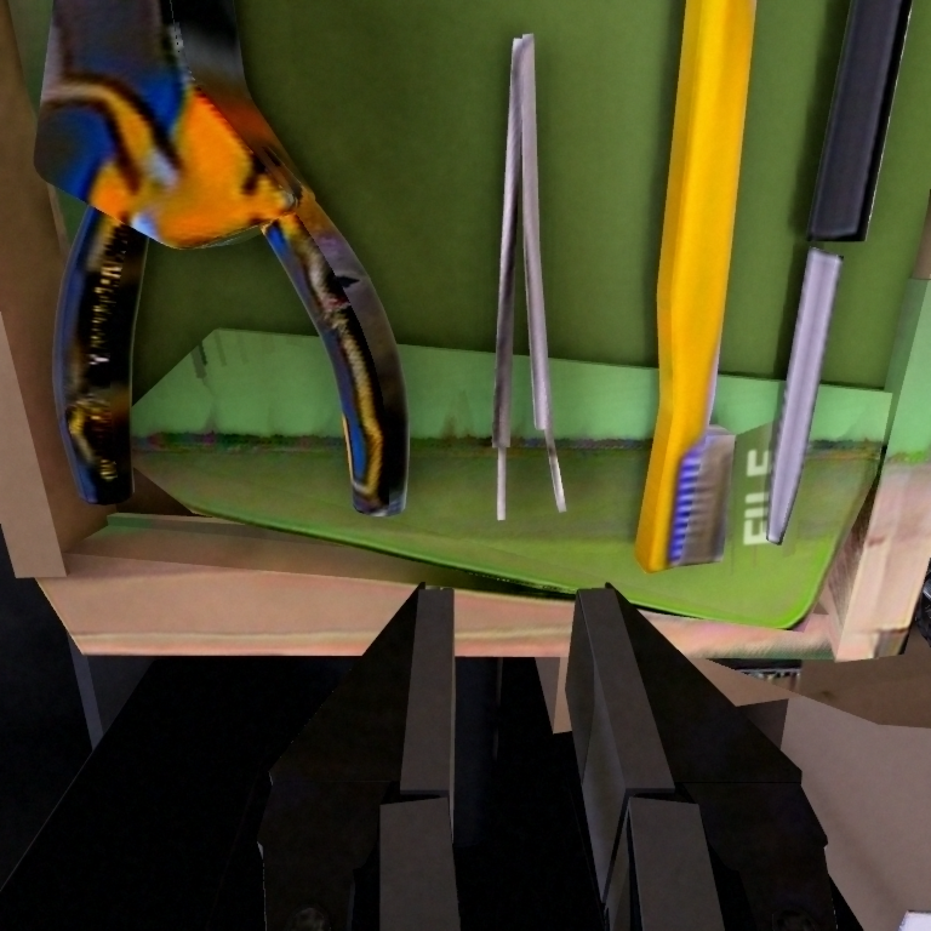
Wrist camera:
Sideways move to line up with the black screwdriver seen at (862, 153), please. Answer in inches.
right: 2.6
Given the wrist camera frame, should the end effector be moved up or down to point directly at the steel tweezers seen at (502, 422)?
up
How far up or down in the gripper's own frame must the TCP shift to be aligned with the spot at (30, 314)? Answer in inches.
up: 1.7
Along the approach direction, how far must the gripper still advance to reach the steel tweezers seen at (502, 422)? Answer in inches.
1.9
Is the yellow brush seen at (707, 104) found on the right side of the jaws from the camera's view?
Yep.
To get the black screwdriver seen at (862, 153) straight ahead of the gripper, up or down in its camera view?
up
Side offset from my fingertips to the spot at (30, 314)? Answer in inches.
left: 4.2
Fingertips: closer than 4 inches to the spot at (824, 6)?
Nope.
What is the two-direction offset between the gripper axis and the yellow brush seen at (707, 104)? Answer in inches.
right: 1.4, up: 3.4
